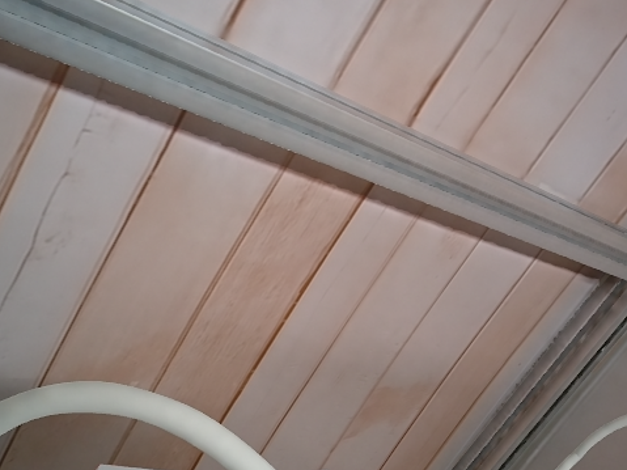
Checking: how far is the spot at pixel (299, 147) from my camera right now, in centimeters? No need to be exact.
42 cm
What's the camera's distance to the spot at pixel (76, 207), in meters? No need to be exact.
0.44 m
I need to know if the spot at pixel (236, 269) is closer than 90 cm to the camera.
yes
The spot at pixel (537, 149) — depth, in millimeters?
578 mm
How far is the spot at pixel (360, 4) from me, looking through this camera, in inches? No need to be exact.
18 in
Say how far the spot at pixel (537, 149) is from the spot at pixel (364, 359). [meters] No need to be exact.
0.19 m
